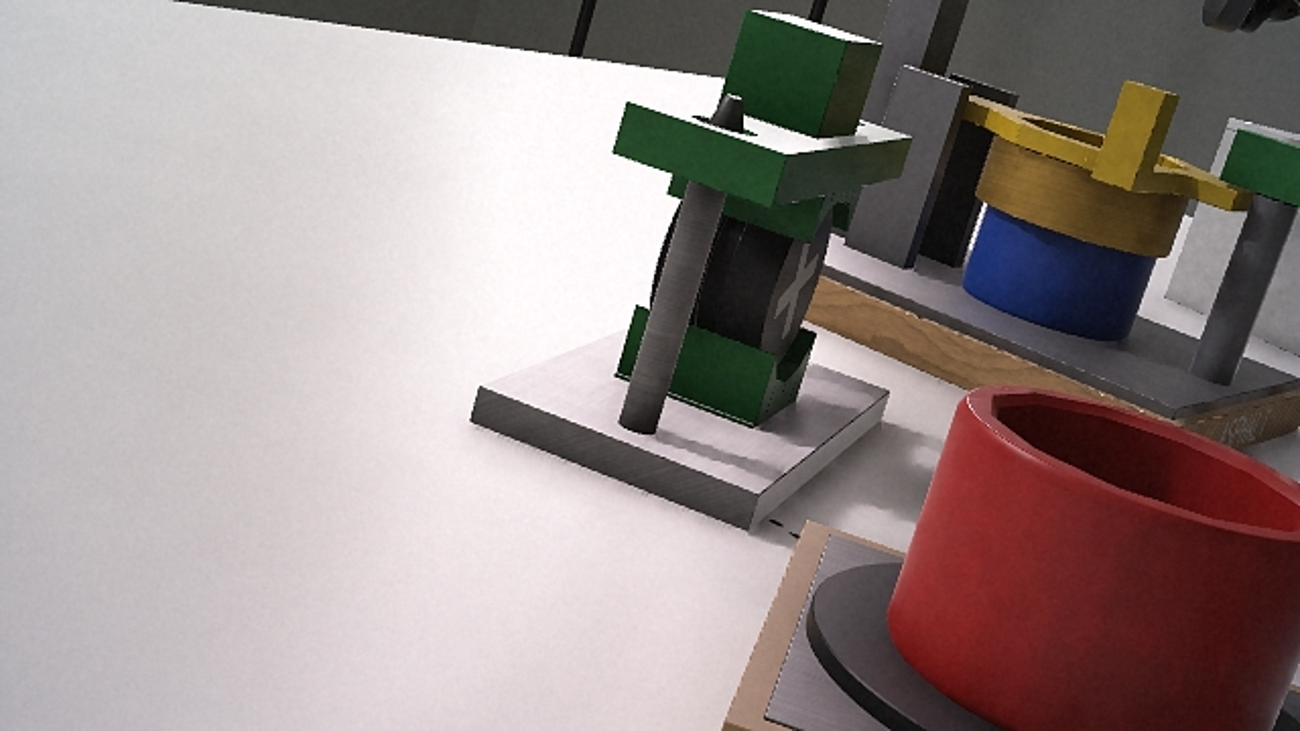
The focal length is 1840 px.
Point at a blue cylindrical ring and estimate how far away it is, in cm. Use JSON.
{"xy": [1093, 299], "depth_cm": 62.8}
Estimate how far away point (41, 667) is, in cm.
26.4
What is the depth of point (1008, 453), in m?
0.269
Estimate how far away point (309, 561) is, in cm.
32.5
